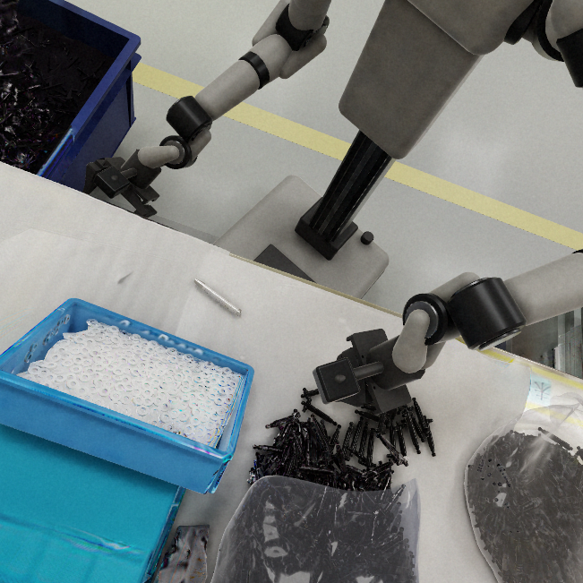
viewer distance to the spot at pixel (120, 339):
23.4 in.
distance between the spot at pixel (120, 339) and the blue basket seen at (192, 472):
7.7 in.
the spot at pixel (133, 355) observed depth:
22.8 in.
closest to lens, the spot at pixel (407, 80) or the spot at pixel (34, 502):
The spot at pixel (34, 502).
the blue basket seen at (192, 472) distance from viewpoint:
19.4 in.
